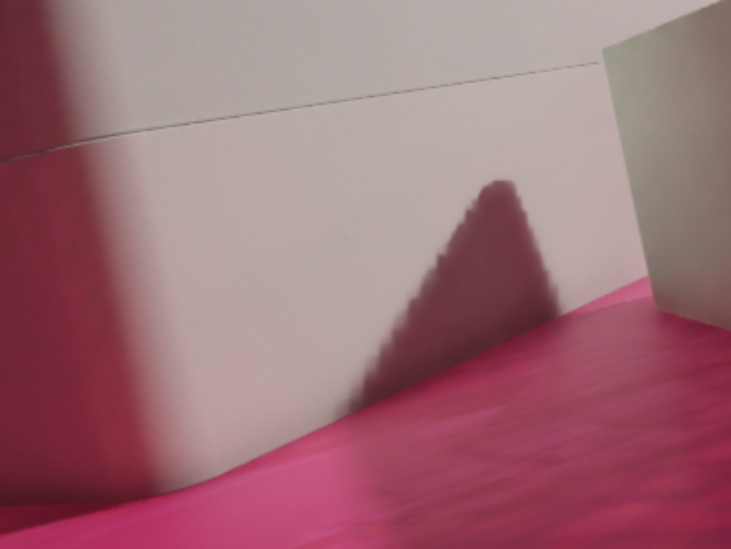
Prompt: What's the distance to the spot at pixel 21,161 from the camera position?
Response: 189 millimeters

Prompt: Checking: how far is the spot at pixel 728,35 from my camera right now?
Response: 184 millimeters

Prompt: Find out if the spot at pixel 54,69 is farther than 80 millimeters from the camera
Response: Yep

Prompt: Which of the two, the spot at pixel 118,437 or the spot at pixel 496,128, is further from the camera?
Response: The spot at pixel 496,128

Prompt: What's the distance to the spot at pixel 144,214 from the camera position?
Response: 188 millimeters

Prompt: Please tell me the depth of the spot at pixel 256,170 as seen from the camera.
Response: 207 millimeters

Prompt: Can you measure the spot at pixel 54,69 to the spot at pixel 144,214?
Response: 24 millimeters

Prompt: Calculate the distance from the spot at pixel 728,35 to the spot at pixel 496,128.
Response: 82 millimeters

